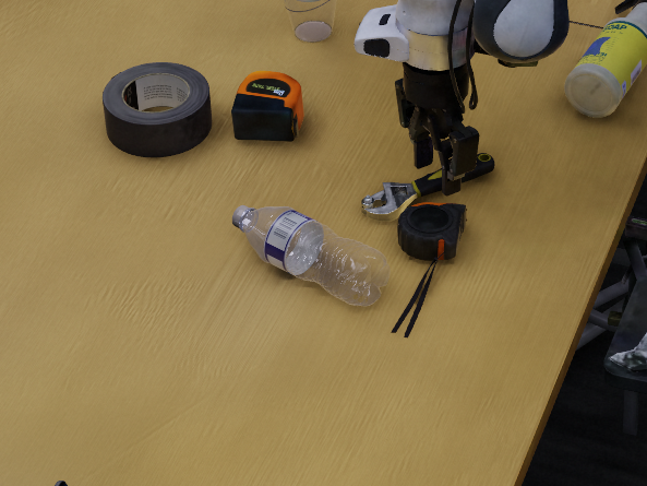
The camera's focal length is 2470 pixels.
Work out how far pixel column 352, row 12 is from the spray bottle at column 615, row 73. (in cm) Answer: ~39 centimeters
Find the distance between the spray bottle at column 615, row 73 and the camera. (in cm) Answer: ~291 centimeters
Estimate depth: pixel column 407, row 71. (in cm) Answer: ~272 centimeters
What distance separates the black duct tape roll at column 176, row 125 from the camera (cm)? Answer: ~289 centimeters
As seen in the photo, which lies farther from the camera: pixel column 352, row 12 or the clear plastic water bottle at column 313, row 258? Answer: Pixel column 352, row 12
